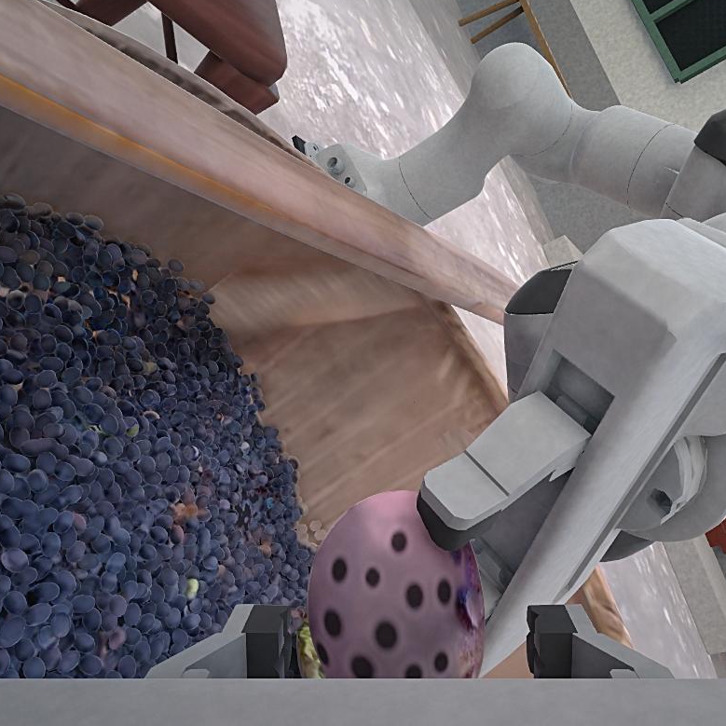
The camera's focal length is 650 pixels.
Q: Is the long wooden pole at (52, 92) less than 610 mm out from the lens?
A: Yep
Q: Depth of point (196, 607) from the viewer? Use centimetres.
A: Around 52.6 cm
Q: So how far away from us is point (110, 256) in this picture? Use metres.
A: Around 0.533 m
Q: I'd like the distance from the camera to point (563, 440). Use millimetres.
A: Around 178 mm
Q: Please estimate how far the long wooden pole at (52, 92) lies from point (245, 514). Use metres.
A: Around 0.454 m
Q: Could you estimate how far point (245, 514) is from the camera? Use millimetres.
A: Around 645 mm
